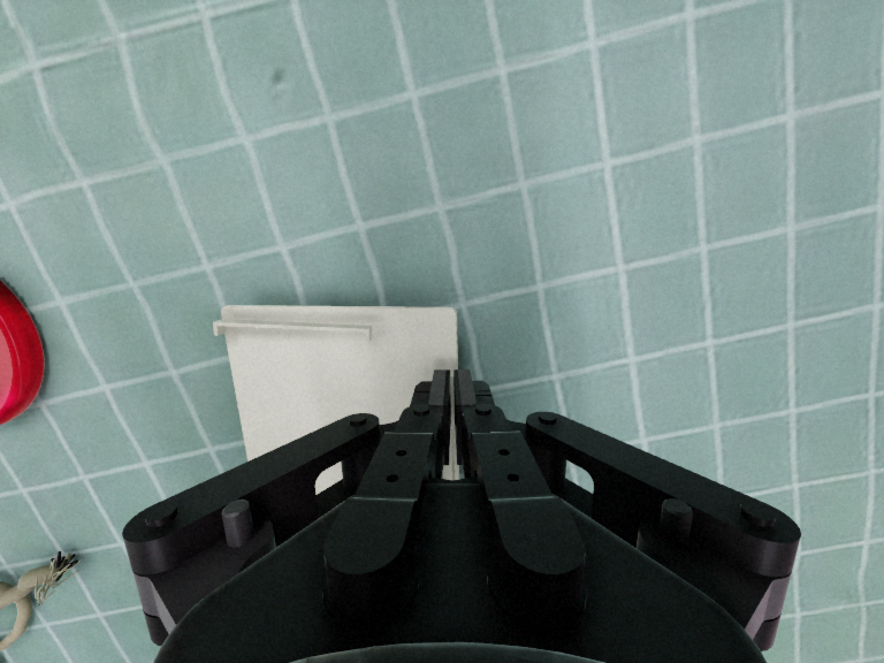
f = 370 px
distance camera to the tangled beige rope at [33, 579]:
21 cm
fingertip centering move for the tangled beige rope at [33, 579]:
left by 24 cm, then down by 13 cm
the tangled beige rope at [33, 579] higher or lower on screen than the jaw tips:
lower
